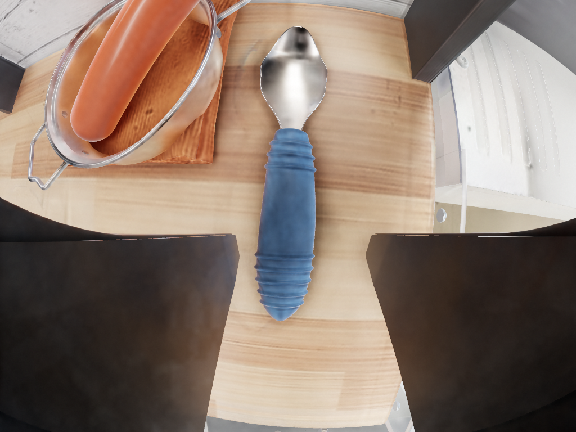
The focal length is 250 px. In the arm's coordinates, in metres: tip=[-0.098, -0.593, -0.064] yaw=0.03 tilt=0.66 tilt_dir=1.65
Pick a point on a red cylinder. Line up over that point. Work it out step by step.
Red cylinder: pixel (89, 116)
Spot straight below the gripper: (303, 243)
Gap right in the picture ≈ -0.092 m
Gap up in the picture ≈ 0.054 m
Picture right, in the arm's axes = (cos(yaw), sin(yaw)) = (cos(0.03), sin(0.03)) = (1.000, 0.030)
Picture up, in the arm's axes = (-sin(yaw), cos(yaw)) = (-0.030, 1.000)
Move = gap right × picture right + gap up × picture up = -0.092 × (1.000, 0.030) + 0.054 × (-0.030, 1.000) = (-0.094, 0.051) m
Goal = tip + move = (-0.098, -0.593) + (-0.094, 0.051) = (-0.192, -0.542) m
Length of the move = √((-0.094)² + 0.051²) = 0.107 m
Lined up to begin with (within 0.02 m)? 0.107 ≥ 0.02, so no
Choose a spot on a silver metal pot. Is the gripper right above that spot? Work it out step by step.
Silver metal pot: pixel (183, 115)
Spot straight below the gripper: (303, 243)
Gap right in the picture ≈ -0.047 m
Gap up in the picture ≈ 0.049 m
Picture right, in the arm's axes = (cos(yaw), sin(yaw)) = (cos(0.03), sin(0.03)) = (1.000, 0.030)
Picture up, in the arm's axes = (-sin(yaw), cos(yaw)) = (-0.030, 1.000)
Move = gap right × picture right + gap up × picture up = -0.047 × (1.000, 0.030) + 0.049 × (-0.030, 1.000) = (-0.048, 0.048) m
Goal = tip + move = (-0.098, -0.593) + (-0.048, 0.048) = (-0.146, -0.545) m
Length of the move = √((-0.048)² + 0.048²) = 0.068 m
Lined up (within 0.02 m)? 0.068 ≥ 0.02, so no
